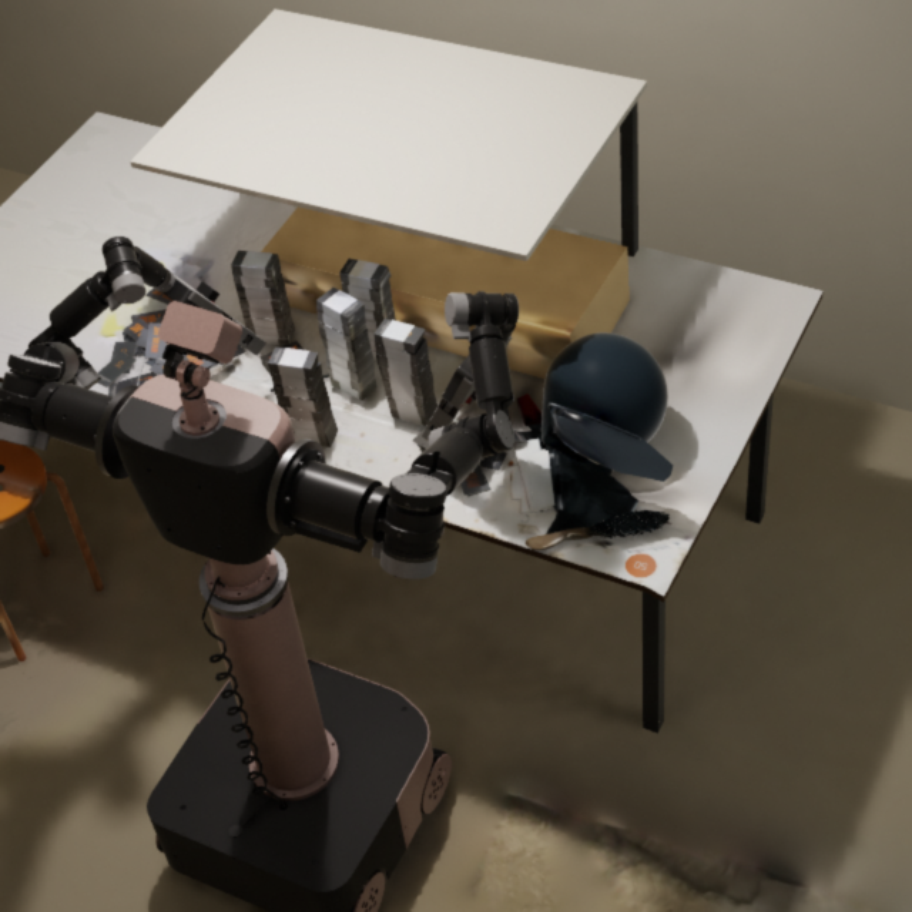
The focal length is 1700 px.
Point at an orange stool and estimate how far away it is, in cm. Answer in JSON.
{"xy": [19, 495], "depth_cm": 392.2}
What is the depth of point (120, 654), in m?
4.156
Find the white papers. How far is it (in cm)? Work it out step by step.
Position in the image: (536, 479)
Endpoints: (510, 478), (551, 473)
Span in pixels = √((551 - 510)² + (478 - 473)²) = 41 px
True span ≈ 8.4 cm
Depth = focal length × true span / span in pixels = 1700 × 8.4 / 41 = 348.3 cm
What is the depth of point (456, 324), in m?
3.014
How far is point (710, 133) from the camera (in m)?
4.158
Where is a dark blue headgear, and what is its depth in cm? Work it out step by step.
Position in the image: (594, 371)
Endpoints: (543, 406), (666, 406)
Span in pixels = 666 - 543 = 123 px
True span ≈ 24.3 cm
Depth = focal length × true span / span in pixels = 1700 × 24.3 / 123 = 335.9 cm
